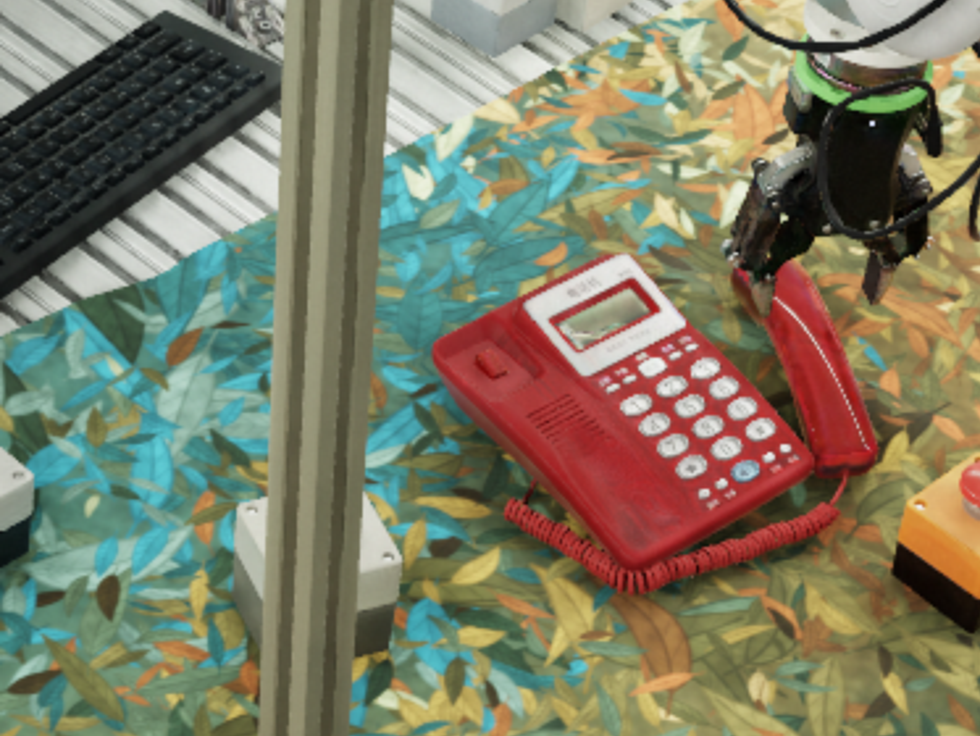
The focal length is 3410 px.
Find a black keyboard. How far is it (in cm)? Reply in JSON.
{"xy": [140, 114], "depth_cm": 235.8}
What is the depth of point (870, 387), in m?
2.289
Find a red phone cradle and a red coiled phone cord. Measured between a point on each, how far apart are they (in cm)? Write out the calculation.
Red phone cradle: at (534, 366), depth ≈ 217.9 cm
Red coiled phone cord: at (524, 516), depth ≈ 212.2 cm
Gap across the image ≈ 9.1 cm
Depth gap = 217.9 − 212.2 = 5.7 cm
Total distance = √(gap across the image² + depth gap²) = √(9.1² + 5.7²) = 10.7 cm
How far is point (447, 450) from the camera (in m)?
2.178
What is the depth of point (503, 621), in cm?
206.8
